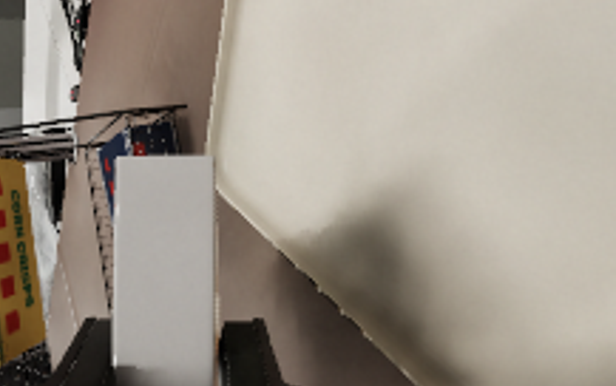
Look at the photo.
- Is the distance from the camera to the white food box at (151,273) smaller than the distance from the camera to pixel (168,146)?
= Yes
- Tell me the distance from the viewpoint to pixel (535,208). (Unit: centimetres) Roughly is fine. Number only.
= 21
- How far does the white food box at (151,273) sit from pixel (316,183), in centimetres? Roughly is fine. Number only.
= 17
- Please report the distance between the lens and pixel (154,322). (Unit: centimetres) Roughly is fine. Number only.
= 14
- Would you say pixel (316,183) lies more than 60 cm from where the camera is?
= No
